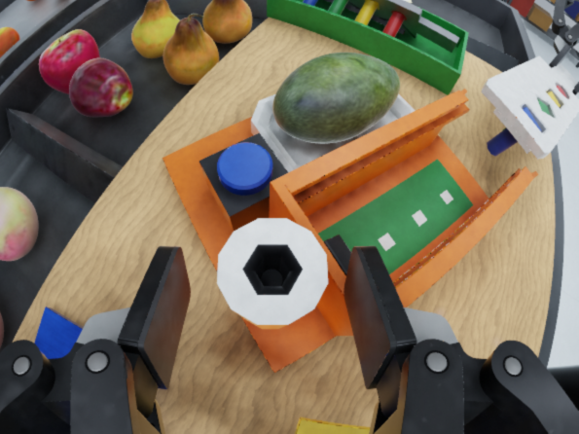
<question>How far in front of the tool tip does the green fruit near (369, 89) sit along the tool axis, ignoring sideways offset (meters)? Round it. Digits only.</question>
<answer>0.10</answer>
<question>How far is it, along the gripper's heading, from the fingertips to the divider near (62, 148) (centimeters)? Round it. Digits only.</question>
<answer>19</answer>
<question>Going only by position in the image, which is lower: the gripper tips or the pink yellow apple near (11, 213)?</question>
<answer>the gripper tips</answer>
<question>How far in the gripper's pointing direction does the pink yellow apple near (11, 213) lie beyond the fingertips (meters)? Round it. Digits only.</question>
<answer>0.11</answer>
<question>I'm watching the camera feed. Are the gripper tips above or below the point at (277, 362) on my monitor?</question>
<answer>above</answer>
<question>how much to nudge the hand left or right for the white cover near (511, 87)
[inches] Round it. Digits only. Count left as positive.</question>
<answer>-7</answer>
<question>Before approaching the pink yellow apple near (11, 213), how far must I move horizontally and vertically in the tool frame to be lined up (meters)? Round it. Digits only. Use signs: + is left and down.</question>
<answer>(0.25, 0.05)</answer>
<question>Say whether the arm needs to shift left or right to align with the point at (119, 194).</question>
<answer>left</answer>
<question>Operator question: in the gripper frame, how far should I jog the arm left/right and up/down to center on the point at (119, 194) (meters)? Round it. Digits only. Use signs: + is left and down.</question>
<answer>(0.11, 0.03)</answer>
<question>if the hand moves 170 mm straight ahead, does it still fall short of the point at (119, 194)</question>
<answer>no</answer>
